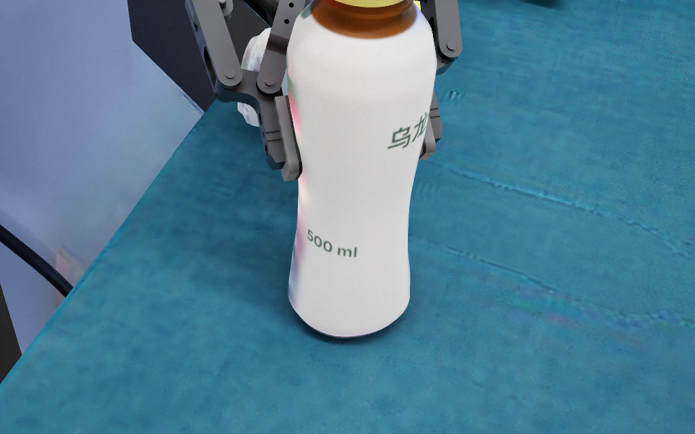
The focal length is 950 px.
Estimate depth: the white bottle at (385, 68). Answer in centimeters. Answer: About 39.7 centimeters from the camera.
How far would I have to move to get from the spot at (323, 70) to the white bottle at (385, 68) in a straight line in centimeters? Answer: Approximately 2.7 centimeters.
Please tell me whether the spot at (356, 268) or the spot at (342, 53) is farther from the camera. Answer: The spot at (356, 268) lies farther out.
